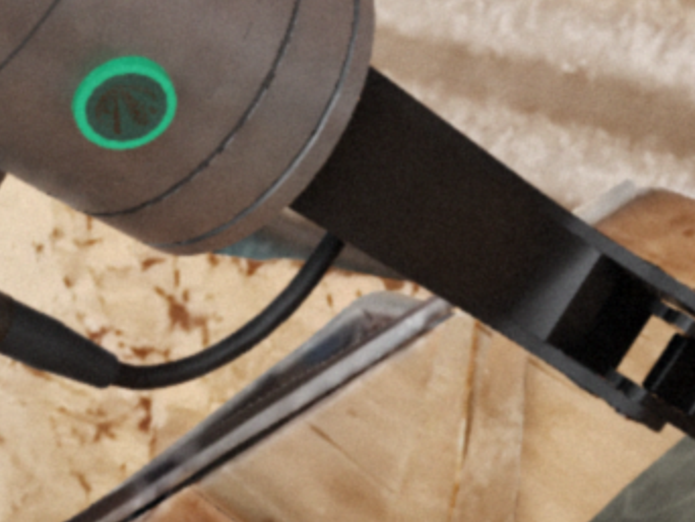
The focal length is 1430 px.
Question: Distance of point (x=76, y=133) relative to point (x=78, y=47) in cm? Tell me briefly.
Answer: 1.4 cm

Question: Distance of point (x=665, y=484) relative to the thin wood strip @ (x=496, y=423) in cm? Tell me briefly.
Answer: 6.0 cm

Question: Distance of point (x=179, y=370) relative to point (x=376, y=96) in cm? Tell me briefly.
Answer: 5.8 cm

